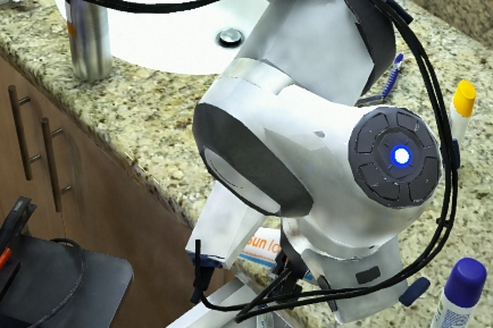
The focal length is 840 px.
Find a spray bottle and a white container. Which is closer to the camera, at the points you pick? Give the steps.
Spray bottle: pixel (95, 26), depth ≈ 109.0 cm
White container: pixel (451, 326), depth ≈ 85.4 cm
Comparison: 85.4 < 109.0
Answer: white container
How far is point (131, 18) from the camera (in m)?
1.467
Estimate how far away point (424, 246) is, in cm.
98.7
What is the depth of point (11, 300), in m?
1.022
